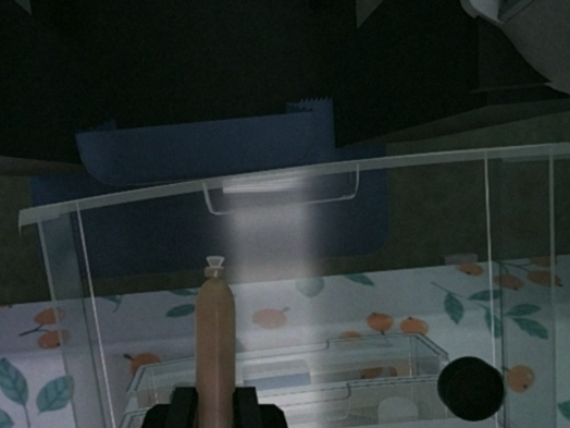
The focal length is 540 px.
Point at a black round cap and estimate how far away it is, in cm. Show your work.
Position in the image: (469, 383)
Endpoints: (453, 413), (489, 364)
Size in the image = sqrt((489 - 453)^2 + (413 - 364)^2) = 61 px
Actual size ≈ 2.8 cm
Distance from the camera = focal length * actual size / size in the image = 540 * 2.8 / 61 = 24.8 cm
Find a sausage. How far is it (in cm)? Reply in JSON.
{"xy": [217, 317], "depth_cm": 14.0}
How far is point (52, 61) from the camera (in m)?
0.586
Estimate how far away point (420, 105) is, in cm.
50.6
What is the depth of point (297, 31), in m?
0.999
